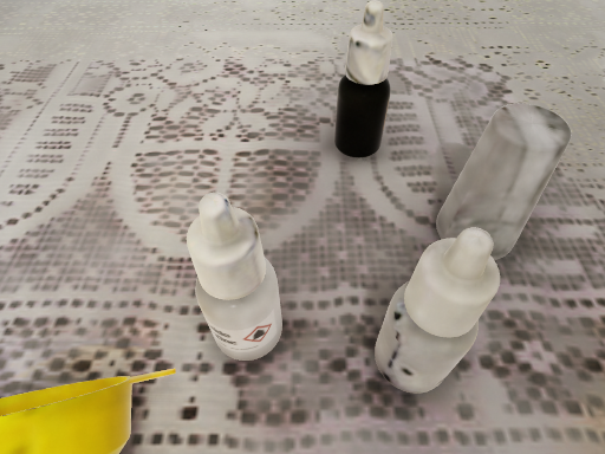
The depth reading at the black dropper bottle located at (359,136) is 18.0 cm.
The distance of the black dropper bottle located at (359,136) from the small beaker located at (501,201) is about 7.2 cm.
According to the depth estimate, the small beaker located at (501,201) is 13.1 cm from the camera.
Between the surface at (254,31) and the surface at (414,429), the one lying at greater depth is the surface at (254,31).
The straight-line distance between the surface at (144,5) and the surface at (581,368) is 35.5 cm.
